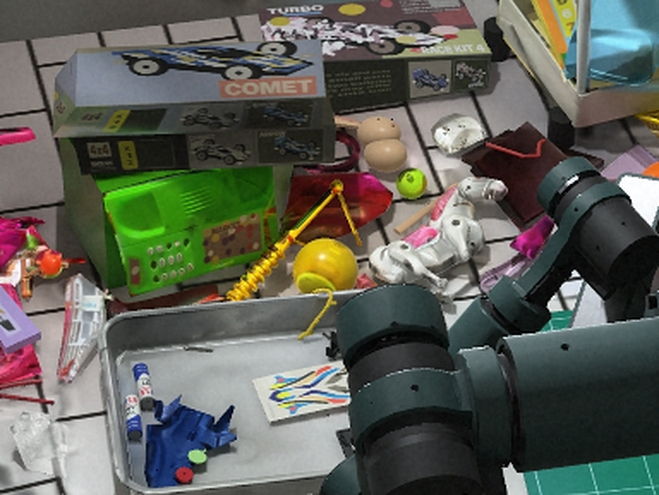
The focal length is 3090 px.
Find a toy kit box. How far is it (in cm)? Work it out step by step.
Position in the image: (256, 146)
Edges: (84, 175), (334, 121)
Size in pixels = sqrt((334 - 84)^2 + (175 - 121)^2) = 256 px
Physical size: about 23.9 cm
Distance = focal length * physical size / size in pixels = 3090 * 23.9 / 256 = 288.5 cm
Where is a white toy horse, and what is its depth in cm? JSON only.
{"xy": [453, 222], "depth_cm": 295.9}
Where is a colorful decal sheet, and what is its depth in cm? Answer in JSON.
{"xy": [304, 397], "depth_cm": 282.1}
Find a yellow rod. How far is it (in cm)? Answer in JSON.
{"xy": [251, 275], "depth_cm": 291.7}
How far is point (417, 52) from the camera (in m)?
3.179
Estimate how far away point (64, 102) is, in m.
2.868
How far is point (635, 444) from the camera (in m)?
2.092
